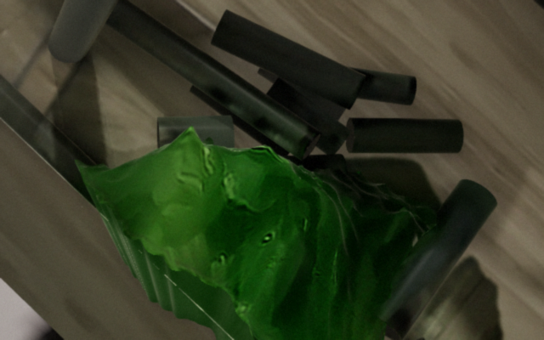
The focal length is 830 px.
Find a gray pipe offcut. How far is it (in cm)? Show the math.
Pixel: (252, 39)
Opposite edges: (217, 26), (359, 93)
Apparent span = √((359 - 217)² + (93 - 26)²) = 157 px
Physical span ≈ 12.2 cm
Depth = focal length · physical span / apparent span = 830 · 12.2 / 157 = 64.5 cm
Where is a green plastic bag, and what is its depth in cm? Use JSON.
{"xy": [188, 206], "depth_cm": 54.8}
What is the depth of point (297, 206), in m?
0.556
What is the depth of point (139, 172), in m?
0.550
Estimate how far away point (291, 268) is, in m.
0.558
